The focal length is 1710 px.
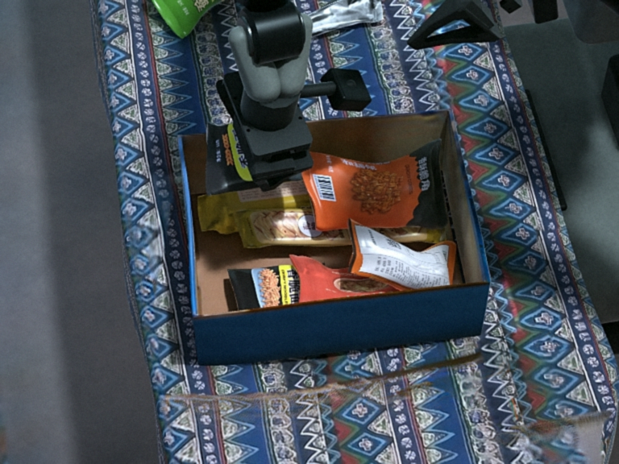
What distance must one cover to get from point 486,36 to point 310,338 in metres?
0.457

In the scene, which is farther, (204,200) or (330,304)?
(204,200)

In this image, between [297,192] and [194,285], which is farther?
[297,192]

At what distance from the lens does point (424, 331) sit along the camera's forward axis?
6.099ft

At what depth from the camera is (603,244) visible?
2.165 meters

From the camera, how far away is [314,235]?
1.911 metres

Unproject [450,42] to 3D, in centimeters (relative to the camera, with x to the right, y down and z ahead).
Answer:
(12.7, -17.1, 154.0)

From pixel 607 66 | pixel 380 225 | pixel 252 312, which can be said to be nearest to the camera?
pixel 252 312

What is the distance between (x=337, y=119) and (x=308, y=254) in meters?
0.158

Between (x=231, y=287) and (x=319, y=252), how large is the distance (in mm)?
109

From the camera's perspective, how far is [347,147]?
1948 mm

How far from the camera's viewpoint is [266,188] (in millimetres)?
1820

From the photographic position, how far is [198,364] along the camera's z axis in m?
1.860

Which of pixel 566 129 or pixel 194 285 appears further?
pixel 566 129

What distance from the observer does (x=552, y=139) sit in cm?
225.8

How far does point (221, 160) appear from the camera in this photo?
71.86 inches

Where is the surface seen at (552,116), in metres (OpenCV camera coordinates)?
(0.324, -0.154, 2.280)

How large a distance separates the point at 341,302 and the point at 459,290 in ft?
0.411

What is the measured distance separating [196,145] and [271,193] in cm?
10.2

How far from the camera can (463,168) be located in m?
1.870

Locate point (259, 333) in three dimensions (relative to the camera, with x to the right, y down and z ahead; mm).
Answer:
(-53, 108, 1815)

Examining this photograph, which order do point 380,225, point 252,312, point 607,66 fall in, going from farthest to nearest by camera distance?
point 607,66 → point 380,225 → point 252,312
